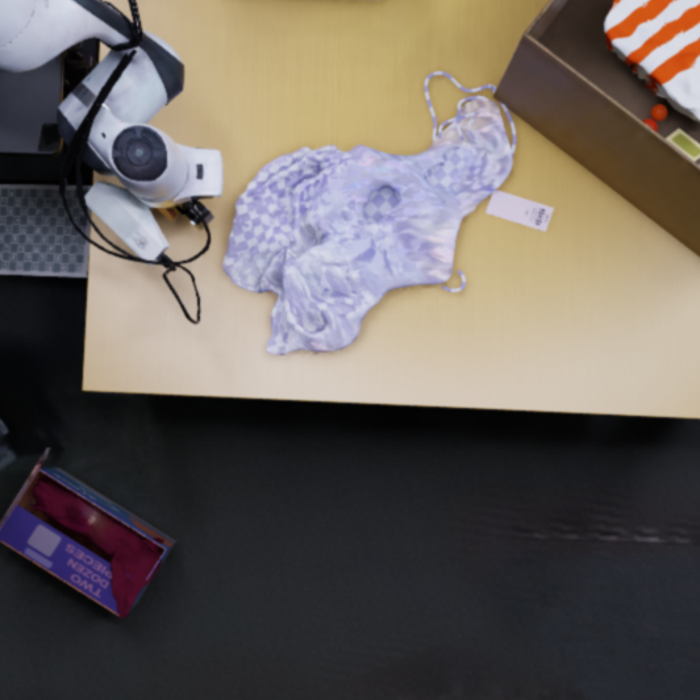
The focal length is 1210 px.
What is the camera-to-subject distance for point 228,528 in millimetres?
2585

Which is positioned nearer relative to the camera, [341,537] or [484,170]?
[484,170]

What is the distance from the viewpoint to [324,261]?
6.041 feet

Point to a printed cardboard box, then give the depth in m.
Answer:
(41, 545), 2.324 m

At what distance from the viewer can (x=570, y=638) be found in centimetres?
261.2

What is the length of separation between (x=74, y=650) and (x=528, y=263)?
51.81 inches

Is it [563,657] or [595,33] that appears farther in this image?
[563,657]

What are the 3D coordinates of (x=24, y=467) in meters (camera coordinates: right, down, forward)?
(-0.694, 0.251, 2.569)

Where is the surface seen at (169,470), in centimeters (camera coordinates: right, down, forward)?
(-38.8, 25.8, 258.9)

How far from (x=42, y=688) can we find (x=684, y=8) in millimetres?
1821

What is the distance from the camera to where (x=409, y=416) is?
2.634 m

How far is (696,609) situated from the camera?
2.636m

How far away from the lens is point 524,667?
8.527ft

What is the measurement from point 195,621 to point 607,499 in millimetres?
931

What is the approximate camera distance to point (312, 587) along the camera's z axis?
2585 millimetres

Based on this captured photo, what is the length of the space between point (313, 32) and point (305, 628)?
50.19 inches

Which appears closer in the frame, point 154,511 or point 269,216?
point 269,216

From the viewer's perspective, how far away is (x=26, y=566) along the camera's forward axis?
8.366 feet
